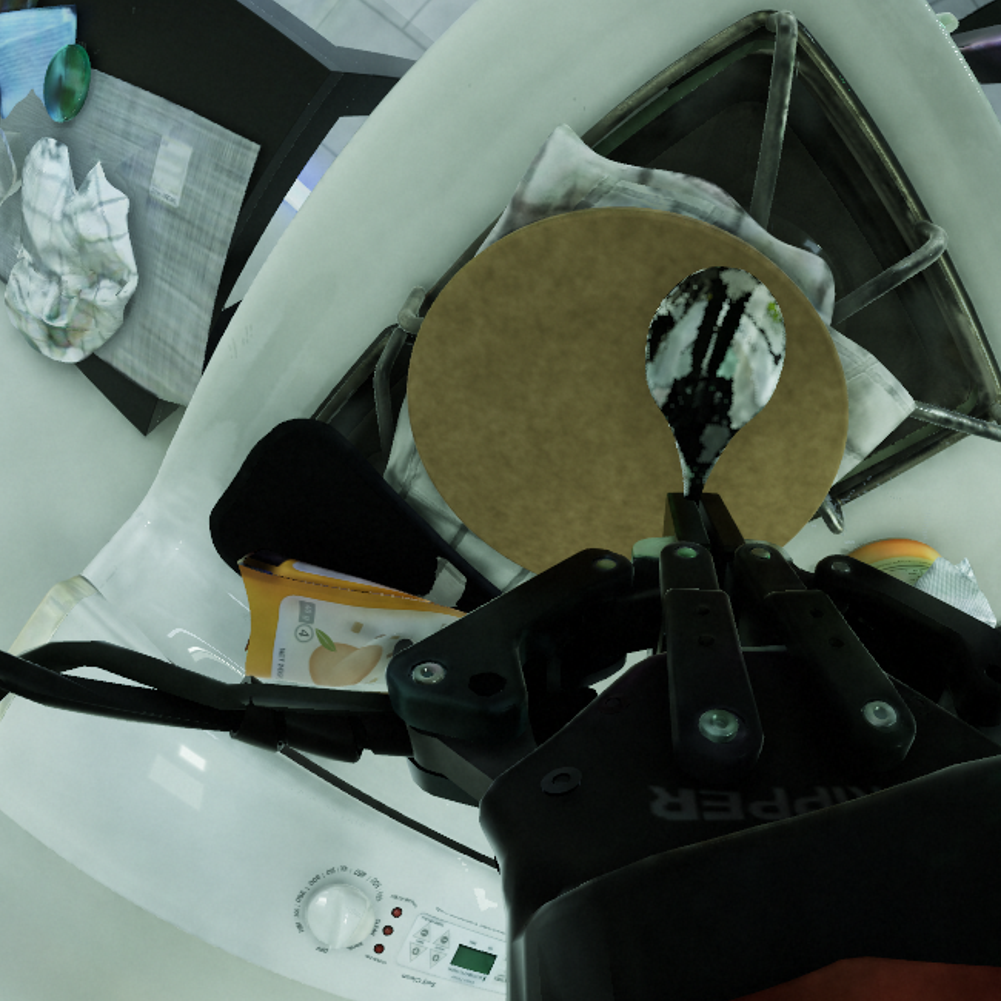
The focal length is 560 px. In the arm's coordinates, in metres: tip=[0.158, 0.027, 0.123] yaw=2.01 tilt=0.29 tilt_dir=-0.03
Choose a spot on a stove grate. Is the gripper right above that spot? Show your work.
Stove grate: at (778, 93)
Going straight down, the gripper lands at: (687, 429)
Error right in the picture ≈ 0.019 m
Error up in the picture ≈ 0.128 m
Picture right, in the arm's axes = (cos(yaw), sin(yaw)) = (cos(2.01), sin(2.01)) = (-0.425, 0.905)
Picture up, in the arm's axes = (-sin(yaw), cos(yaw)) = (-0.905, -0.425)
Move = error right × picture right + error up × picture up = 0.019 × (-0.425, 0.905) + 0.128 × (-0.905, -0.425) = (-0.124, -0.037) m
Goal = tip + move = (0.158, 0.027) + (-0.124, -0.037) = (0.034, -0.010) m
Distance to move = √((-0.124)² + (-0.037)²) = 0.129 m
Lined up (within 0.02 m)? 0.129 ≥ 0.02, so no
